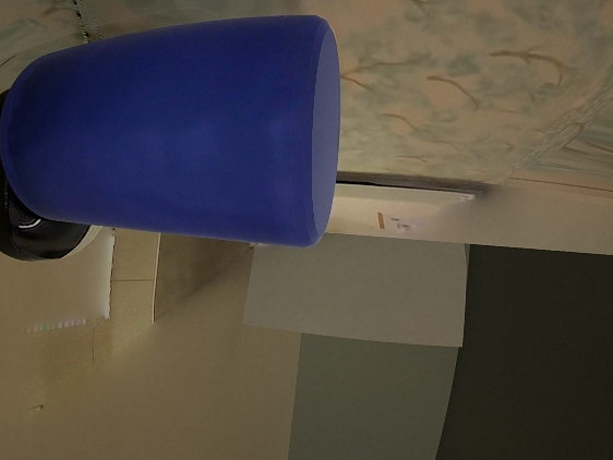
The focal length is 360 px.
The 3D distance between point (283, 197) and the blue tapered cylinder at pixel (131, 124) comes to 157 mm.
In this image, the depth of the blue tapered cylinder at pixel (131, 124) is roughly 297 mm.
Comparing point (326, 178) with point (319, 131), the nearer to the camera is point (319, 131).
As for point (283, 197) and point (175, 221), the farther away is point (175, 221).
The distance between the lens and point (251, 33) is 292 mm.
